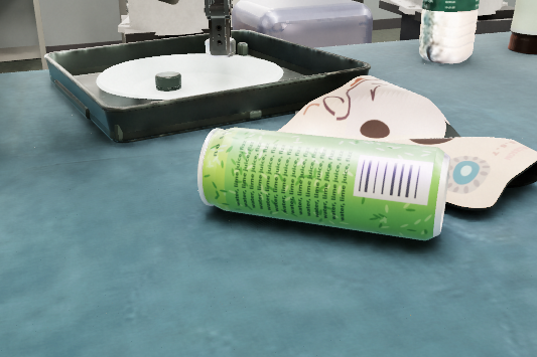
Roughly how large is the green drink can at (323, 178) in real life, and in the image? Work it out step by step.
Physical span ~ 14.7 cm
Endpoints: (199, 160), (446, 196)
Span in the image = sqrt((446 - 199)**2 + (196 - 160)**2) = 250 px
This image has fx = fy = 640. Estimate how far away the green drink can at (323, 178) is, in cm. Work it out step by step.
Depth = focal length * physical span / span in the image = 640 * 14.7 / 250 = 37.6 cm
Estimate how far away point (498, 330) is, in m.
0.298
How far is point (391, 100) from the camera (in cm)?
55.5
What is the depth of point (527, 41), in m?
0.814
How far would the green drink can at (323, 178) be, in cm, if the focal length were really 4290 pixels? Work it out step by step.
Depth = focal length * physical span / span in the image = 4290 * 14.7 / 250 = 252.3 cm
